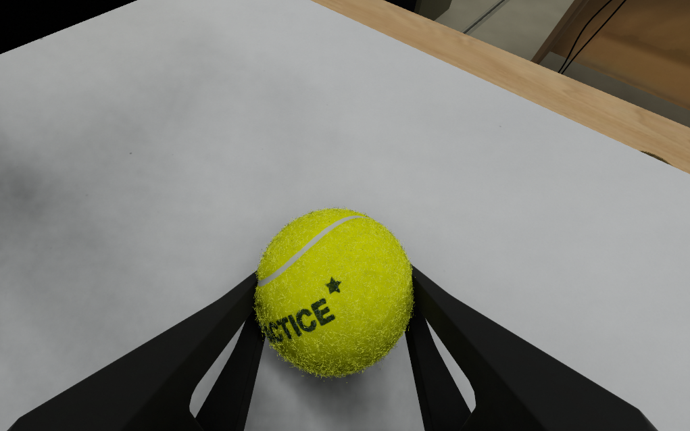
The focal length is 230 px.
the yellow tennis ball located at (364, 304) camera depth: 7 cm
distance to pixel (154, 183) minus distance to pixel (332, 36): -9 cm
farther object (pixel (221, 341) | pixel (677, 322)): Pixel (677, 322)
